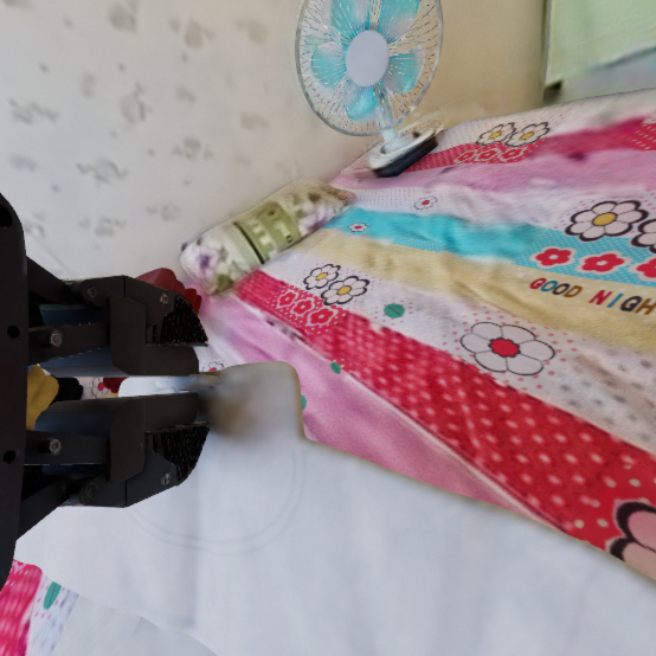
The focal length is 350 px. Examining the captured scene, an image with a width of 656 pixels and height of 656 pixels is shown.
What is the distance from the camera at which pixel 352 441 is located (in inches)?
15.61

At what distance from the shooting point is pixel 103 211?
0.903 meters

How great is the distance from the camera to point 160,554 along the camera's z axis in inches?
6.96

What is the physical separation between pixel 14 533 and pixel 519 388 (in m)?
0.406

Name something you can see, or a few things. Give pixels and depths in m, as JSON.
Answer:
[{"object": "green floral pillow", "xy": [280, 227], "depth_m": 0.947}]

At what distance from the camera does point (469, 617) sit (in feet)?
0.339

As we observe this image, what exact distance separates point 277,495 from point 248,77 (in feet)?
3.809

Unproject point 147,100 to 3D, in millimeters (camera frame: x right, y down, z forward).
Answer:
(-448, -545, 903)

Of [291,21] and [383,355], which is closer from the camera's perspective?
[383,355]

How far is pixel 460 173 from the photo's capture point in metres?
0.854

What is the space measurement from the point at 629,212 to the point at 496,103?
1.316 meters

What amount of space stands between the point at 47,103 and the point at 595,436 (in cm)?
115.0

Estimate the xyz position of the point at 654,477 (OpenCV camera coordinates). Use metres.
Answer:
(0.251, 0.119, 0.268)

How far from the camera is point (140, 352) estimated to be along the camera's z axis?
0.403ft

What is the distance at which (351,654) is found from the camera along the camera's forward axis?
11.6cm

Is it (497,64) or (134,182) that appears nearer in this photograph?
(134,182)

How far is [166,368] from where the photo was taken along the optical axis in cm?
14.6

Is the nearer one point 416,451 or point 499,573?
point 499,573
